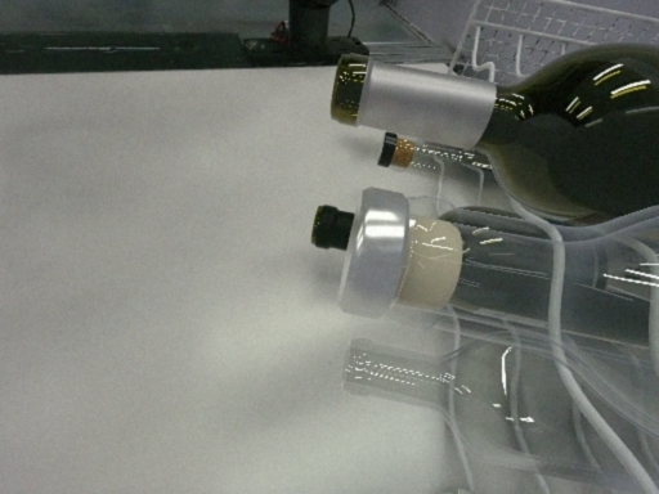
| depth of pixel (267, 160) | 33.4 cm |
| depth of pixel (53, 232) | 24.9 cm |
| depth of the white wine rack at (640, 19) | 27.4 cm |
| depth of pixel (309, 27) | 45.7 cm |
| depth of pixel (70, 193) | 27.5 cm |
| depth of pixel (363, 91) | 12.9 cm |
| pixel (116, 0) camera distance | 55.8 cm |
